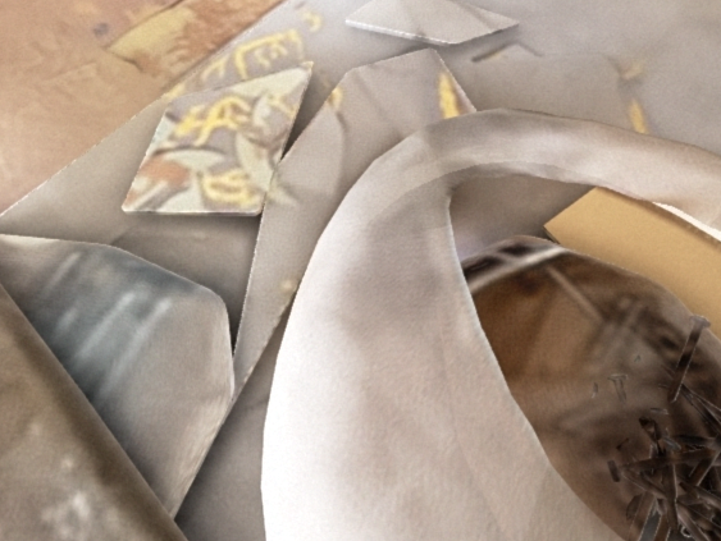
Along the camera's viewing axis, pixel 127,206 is 14.9 centimeters out.
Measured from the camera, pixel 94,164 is 15.6 centimeters away.
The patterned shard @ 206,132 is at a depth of 15.6 centimeters.
